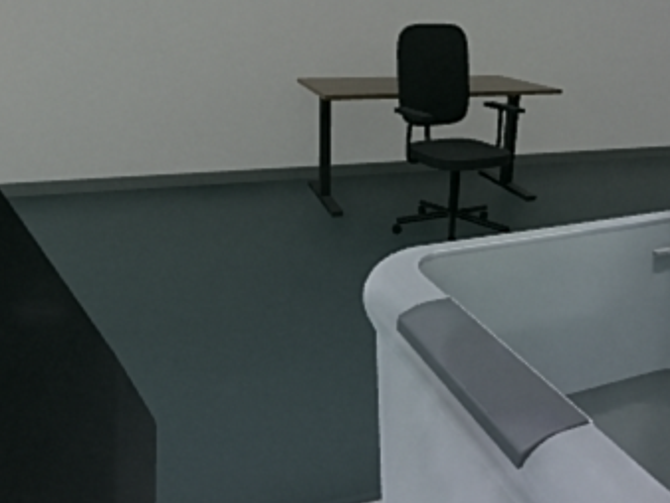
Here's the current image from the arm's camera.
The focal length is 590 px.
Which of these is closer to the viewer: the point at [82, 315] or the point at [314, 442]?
point at [82, 315]
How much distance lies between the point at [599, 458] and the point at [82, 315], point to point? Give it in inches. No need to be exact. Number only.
6
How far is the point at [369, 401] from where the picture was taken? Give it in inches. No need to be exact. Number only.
77
